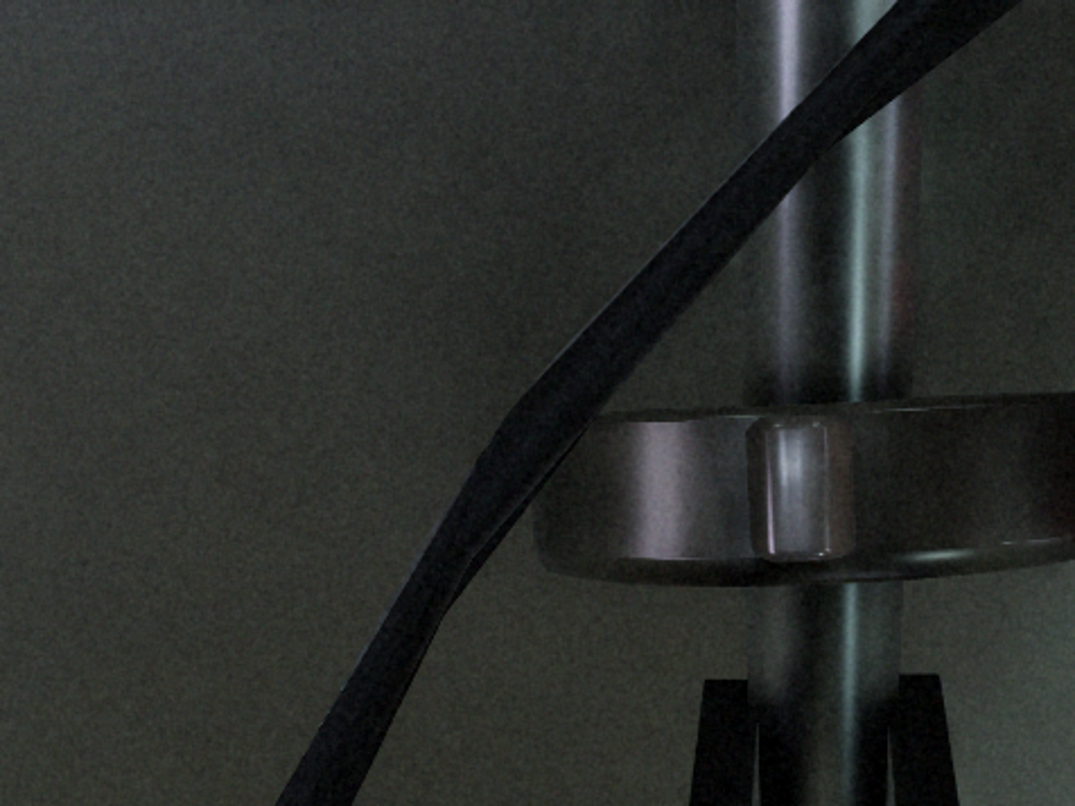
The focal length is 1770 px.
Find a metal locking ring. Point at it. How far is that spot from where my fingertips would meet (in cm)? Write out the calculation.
Where the fingertips would meet: at (821, 758), depth ~ 21.4 cm
Metal locking ring: at (665, 524), depth ~ 17.1 cm
Forward = object depth - fingertip depth = 17.1 - 21.4 = -4.3 cm
Right of the fingertips ~ -1.6 cm
Down from the fingertips ~ -2.5 cm
Total distance = sqrt(forward**2 + right**2 + down**2) = sqrt((-4.3)**2 + (-1.6)**2 + (-2.5)**2) = 5.2 cm
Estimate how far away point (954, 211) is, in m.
0.27
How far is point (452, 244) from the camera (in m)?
0.28
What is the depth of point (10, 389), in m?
0.29
